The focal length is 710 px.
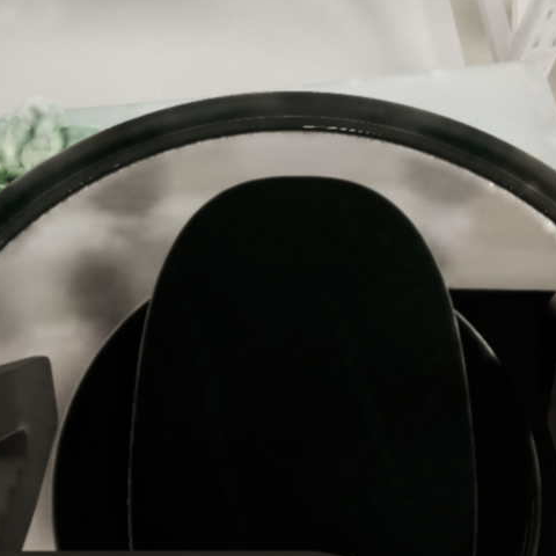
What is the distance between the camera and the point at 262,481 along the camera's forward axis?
4.50 inches

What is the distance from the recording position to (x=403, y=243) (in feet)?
0.449

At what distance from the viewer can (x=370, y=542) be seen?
0.366 ft

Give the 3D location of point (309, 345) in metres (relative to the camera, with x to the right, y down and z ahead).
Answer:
(0.006, 0.012, 0.123)

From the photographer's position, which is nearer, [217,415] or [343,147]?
[217,415]

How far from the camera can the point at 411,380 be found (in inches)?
4.83

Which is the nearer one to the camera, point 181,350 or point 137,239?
point 181,350

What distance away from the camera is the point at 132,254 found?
18.6 cm

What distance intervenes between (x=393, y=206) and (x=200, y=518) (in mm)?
69

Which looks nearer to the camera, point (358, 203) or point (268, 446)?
point (268, 446)

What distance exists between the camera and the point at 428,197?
7.66 inches

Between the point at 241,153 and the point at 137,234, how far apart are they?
0.038m

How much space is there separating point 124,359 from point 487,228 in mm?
100

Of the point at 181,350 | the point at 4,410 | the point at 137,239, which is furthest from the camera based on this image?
the point at 137,239

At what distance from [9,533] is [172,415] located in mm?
30

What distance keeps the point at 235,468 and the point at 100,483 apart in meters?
0.045

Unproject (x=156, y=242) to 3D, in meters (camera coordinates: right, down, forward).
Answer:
(-0.032, -0.009, 0.188)

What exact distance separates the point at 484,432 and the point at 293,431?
0.177 feet

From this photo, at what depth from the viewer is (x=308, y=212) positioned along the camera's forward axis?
5.49 inches

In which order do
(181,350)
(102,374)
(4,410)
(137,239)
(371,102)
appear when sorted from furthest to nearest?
(371,102)
(137,239)
(102,374)
(181,350)
(4,410)

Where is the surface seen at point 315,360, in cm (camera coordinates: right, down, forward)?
(0.6, 1.4, 12.2)

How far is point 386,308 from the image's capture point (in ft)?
0.420

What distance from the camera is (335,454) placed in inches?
4.55
